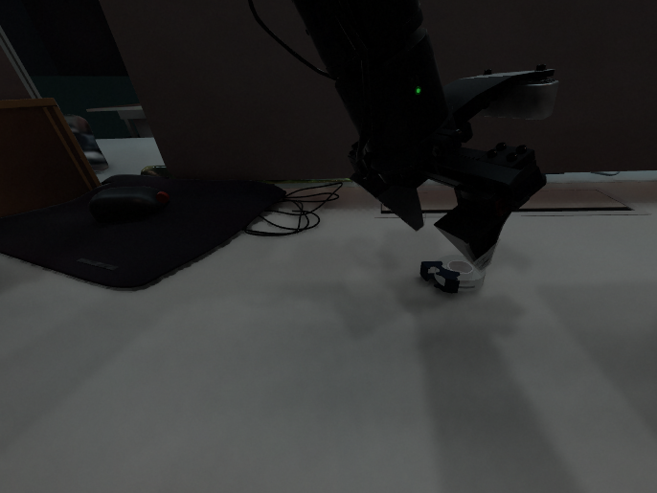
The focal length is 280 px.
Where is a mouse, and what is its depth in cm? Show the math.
Position in the image: (104, 208)
Edge pixels: (89, 208), (169, 196)
Apparent size = sqrt((169 - 89)^2 + (208 - 196)^2) = 81 px
Actual size ≈ 12.3 cm
Depth = focal length * actual size / apparent size = 280 * 12.3 / 81 = 42.5 cm
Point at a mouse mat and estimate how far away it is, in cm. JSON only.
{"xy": [197, 216], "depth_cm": 43.0}
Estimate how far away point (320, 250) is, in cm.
35.8
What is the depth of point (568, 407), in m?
0.180
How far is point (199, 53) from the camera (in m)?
0.455
